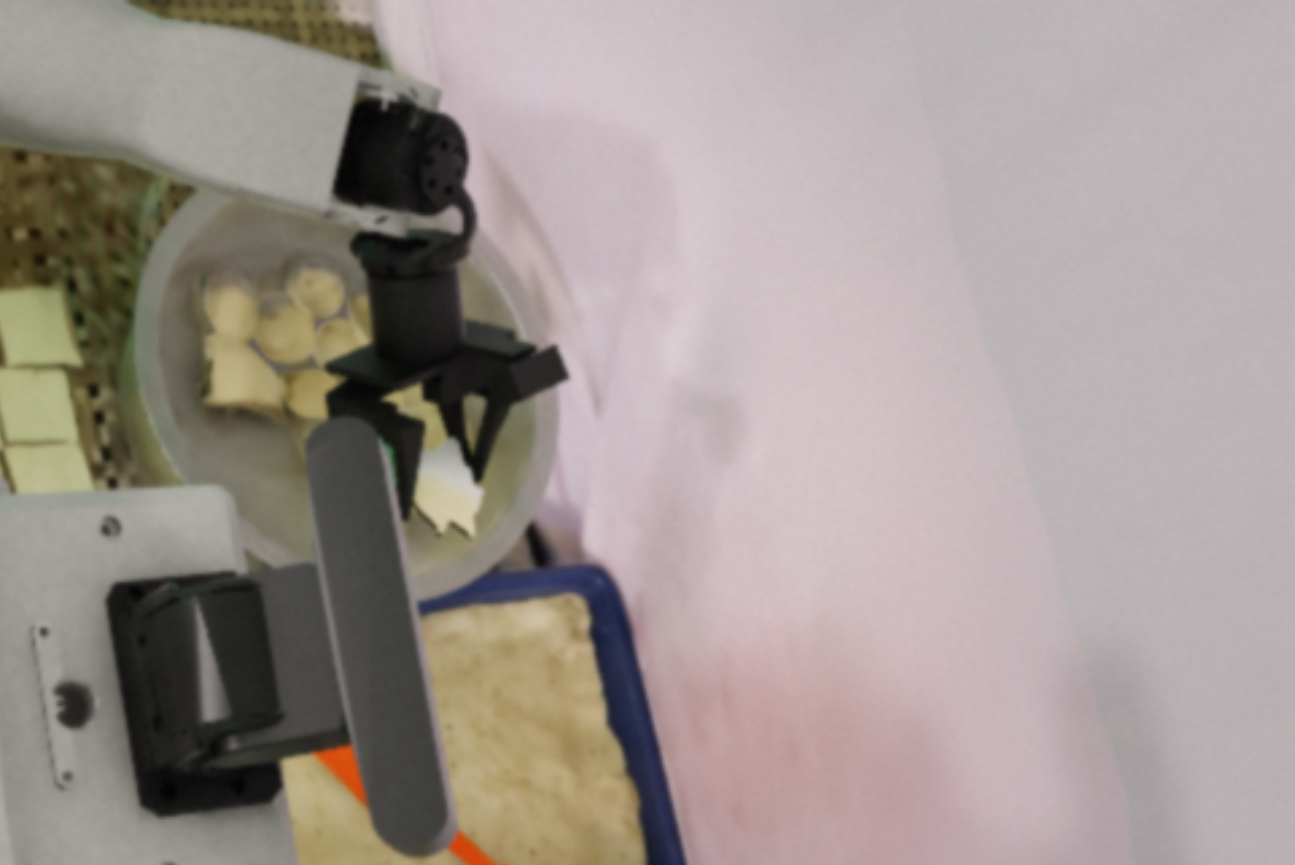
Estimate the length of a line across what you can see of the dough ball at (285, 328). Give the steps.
Real size ≈ 5.2 cm
Edges: (285, 291), (285, 363)
Size in pixels = 363 - 291 = 72 px
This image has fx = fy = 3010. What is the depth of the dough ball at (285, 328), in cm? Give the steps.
Depth = focal length · real size / size in pixels = 3010 · 5.2 / 72 = 217.4 cm
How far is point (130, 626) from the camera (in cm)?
122.4
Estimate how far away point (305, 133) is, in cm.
174.0
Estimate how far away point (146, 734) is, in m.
1.218
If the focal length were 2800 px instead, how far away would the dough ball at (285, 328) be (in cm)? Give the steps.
Depth = focal length · real size / size in pixels = 2800 · 5.2 / 72 = 202.2 cm
